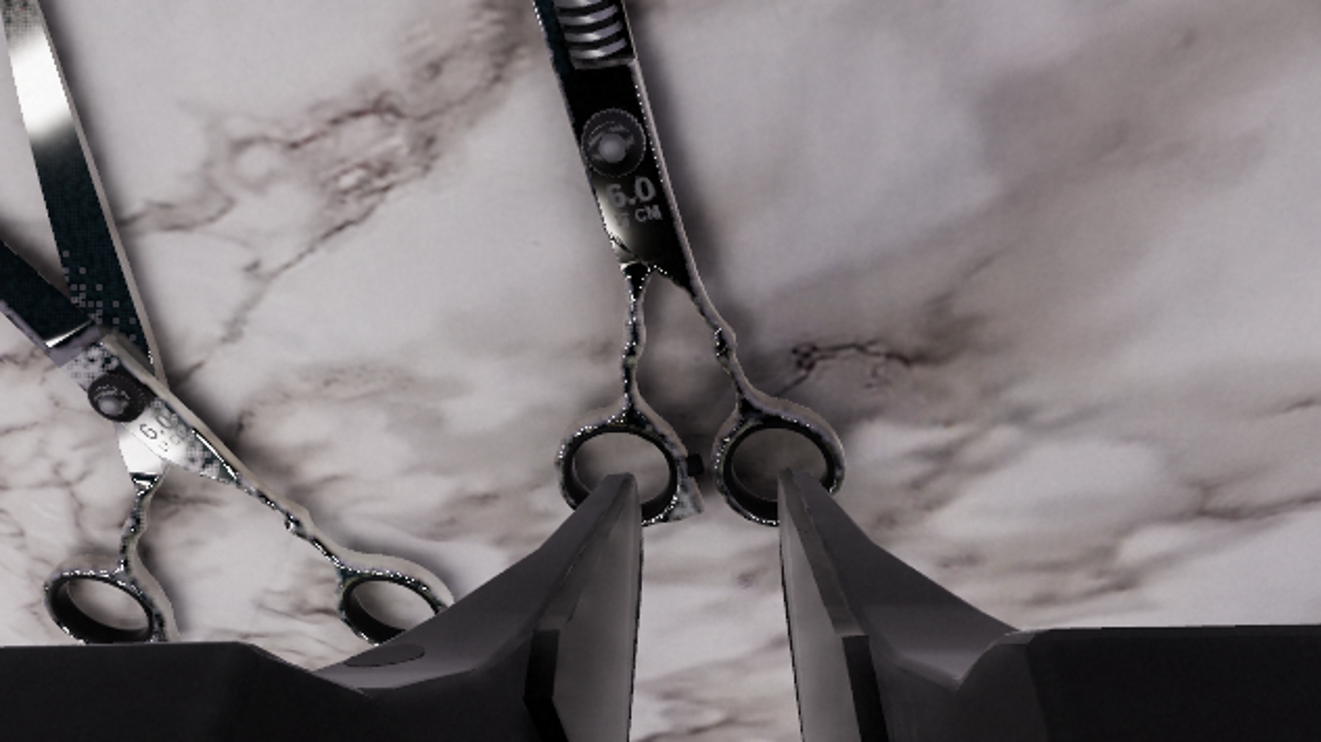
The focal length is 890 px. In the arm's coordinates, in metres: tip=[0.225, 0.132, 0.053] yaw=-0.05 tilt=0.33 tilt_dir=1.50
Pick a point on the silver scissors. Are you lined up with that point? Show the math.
Silver scissors: at (107, 354)
Spot straight below the gripper: (712, 390)
Error right in the image ≈ -0.105 m
Error up in the image ≈ 0.017 m
Image right, in the arm's axes = (cos(yaw), sin(yaw)) = (cos(-0.05), sin(-0.05)) = (0.999, -0.050)
Image up, in the arm's axes = (-sin(yaw), cos(yaw)) = (0.050, 0.999)
Move = error right × image right + error up × image up = -0.105 × (0.999, -0.050) + 0.017 × (0.050, 0.999) = (-0.104, 0.022) m
Goal = tip + move = (0.225, 0.132) + (-0.104, 0.022) = (0.121, 0.154) m
Distance to move = √((-0.104)² + 0.022²) = 0.106 m
Lined up (within 0.02 m)? 0.106 ≥ 0.02, so no
